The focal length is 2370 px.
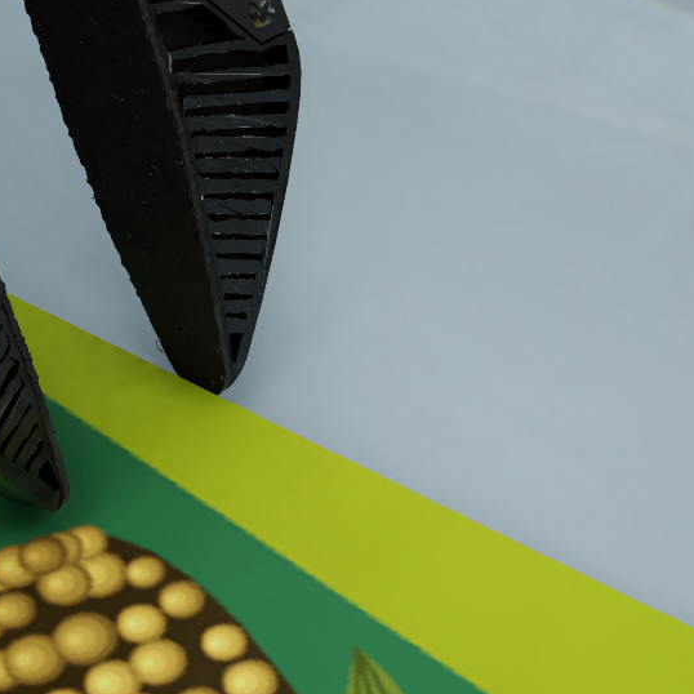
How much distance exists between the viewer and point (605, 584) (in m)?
0.338

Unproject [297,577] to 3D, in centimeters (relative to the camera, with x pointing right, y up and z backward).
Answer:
(-0.7, -3.3, -33.9)

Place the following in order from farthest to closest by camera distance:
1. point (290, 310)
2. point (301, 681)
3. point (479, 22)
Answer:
point (479, 22) > point (290, 310) > point (301, 681)

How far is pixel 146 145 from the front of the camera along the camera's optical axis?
34.7 centimetres

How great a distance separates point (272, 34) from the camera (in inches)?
13.84

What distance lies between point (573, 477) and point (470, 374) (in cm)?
2.6

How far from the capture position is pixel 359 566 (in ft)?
1.118

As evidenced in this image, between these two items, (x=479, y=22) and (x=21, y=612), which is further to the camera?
(x=479, y=22)

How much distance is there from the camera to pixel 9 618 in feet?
1.095

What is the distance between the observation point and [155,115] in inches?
13.48

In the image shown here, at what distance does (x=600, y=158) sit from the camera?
1.345 ft

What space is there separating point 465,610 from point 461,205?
90mm

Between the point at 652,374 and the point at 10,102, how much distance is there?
0.126 metres

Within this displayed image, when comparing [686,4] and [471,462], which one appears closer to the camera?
[471,462]

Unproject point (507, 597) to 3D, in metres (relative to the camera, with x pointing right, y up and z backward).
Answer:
(0.023, -0.036, -0.337)

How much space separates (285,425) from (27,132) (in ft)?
0.272

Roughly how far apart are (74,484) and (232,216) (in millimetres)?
47

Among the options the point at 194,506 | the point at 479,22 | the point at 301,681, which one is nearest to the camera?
the point at 301,681

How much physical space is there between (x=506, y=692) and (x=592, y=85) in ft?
0.452

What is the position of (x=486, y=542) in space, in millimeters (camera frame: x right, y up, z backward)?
(20, -28, -344)

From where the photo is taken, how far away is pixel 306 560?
34.2 cm

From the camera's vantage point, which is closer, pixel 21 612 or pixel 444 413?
pixel 21 612

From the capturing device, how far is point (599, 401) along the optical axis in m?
0.369
